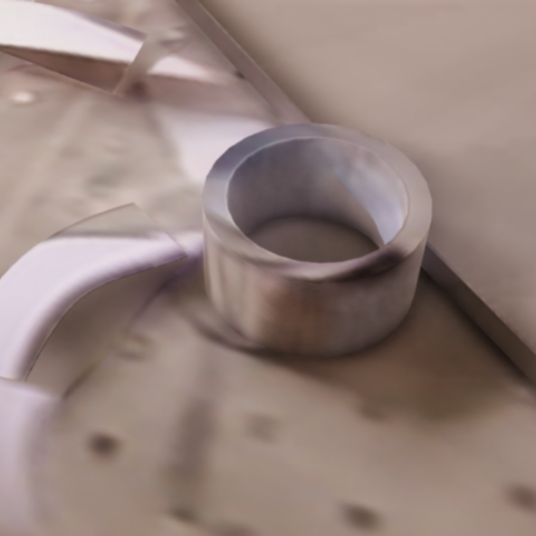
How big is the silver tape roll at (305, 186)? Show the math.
Physical size ≈ 10.7 cm
Edges: (316, 123), (316, 357)
Size in the image = 357 - 123 = 234 px
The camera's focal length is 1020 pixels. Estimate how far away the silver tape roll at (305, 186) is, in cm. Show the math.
Depth = focal length × physical size / size in the image = 1020 × 10.7 / 234 = 46.6 cm
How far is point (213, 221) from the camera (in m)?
0.42
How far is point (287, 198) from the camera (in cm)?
47.7
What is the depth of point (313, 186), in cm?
47.3
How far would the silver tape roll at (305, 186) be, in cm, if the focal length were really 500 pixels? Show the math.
Depth = focal length × physical size / size in the image = 500 × 10.7 / 234 = 22.9 cm
